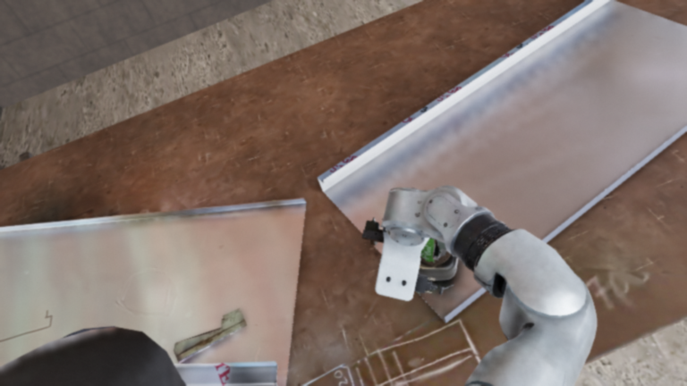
1. does the camera sit more than 2 meters from the spot at pixel (x=240, y=195)
(yes/no)
No.
2. What's the range from the camera to the spot at pixel (x=365, y=272)? Reply in plain English.
Its depth is about 0.778 meters.
3. depth from camera for the spot at pixel (x=649, y=376)
Reply in plain English.
About 1.256 meters.
4. Determine whether the spot at pixel (x=305, y=311) is positioned farther from the camera than the spot at pixel (x=111, y=241). (yes/no)
No.
5. Compute the depth of the spot at pixel (x=82, y=244) in camera coordinates. Reply in plain English.
About 0.944 meters from the camera.
6. Find the depth of the spot at pixel (x=573, y=75). Reply in plain English.
About 0.954 meters from the camera.
7. Please determine how far apart the spot at pixel (x=111, y=241) and the spot at pixel (x=365, y=272) are. Reply in plain English.
My estimate is 0.512 meters.
